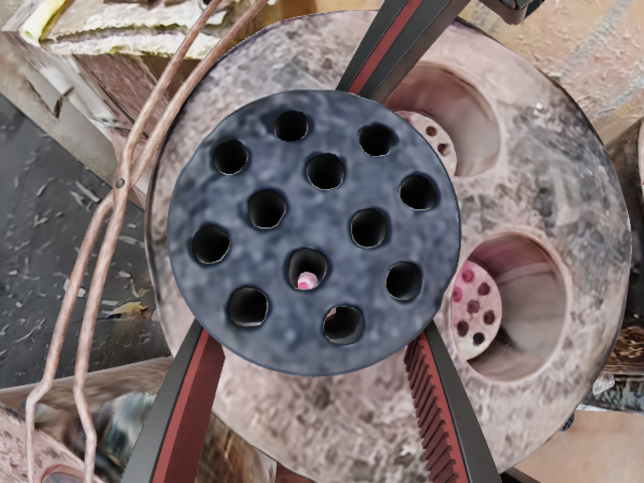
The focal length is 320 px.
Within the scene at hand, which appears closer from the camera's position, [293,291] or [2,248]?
[293,291]

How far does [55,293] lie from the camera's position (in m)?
0.39

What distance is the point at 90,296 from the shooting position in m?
0.14

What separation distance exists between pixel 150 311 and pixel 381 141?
0.79 metres

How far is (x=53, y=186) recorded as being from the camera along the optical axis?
0.35 metres

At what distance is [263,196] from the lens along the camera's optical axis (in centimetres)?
10.5

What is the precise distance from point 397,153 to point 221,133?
0.06m

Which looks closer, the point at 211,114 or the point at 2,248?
the point at 211,114

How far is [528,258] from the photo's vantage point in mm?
233

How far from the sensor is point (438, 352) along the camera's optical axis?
0.304 feet

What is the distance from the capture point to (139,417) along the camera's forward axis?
0.737ft

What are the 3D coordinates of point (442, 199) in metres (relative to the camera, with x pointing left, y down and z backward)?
(-0.041, -0.014, -0.102)

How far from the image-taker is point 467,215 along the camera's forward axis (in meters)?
0.20

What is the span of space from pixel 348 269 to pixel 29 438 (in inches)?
9.58

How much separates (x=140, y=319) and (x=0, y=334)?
0.41 m

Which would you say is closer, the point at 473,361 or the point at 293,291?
the point at 293,291

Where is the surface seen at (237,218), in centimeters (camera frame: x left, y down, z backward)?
(2.7, -0.7, -9.8)
